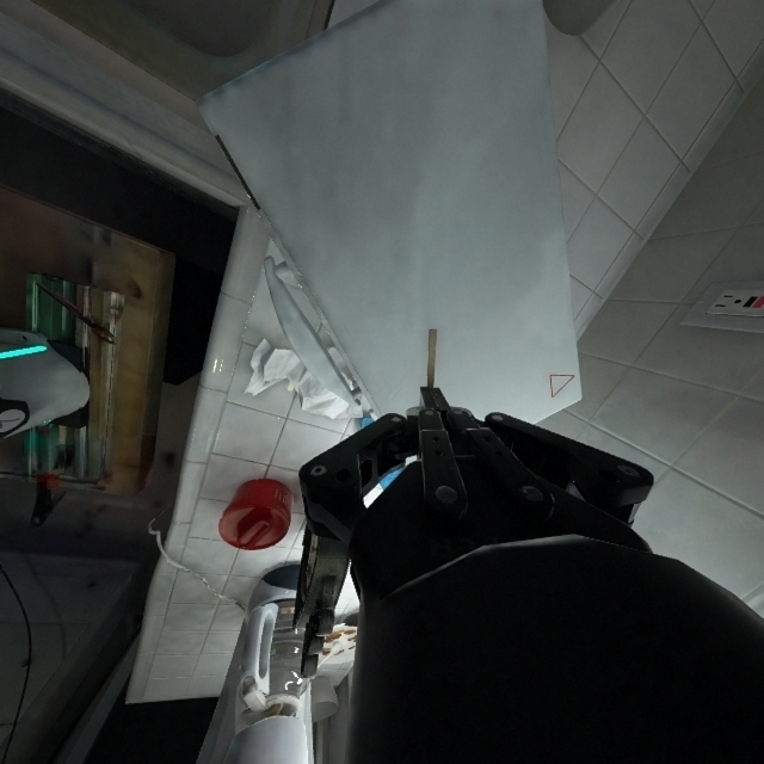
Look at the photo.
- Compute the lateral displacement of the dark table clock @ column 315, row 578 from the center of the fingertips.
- That's 12.8 centimetres left.
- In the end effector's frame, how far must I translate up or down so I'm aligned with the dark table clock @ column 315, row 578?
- It's 30.1 centimetres down in the gripper's frame.
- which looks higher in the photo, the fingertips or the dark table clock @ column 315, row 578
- In the photo, the fingertips appear higher than the dark table clock @ column 315, row 578.
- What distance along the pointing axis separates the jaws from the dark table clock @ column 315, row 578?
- About 5.0 centimetres, forward only.
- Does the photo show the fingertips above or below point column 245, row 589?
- The fingertips appear above point column 245, row 589 in the photo.
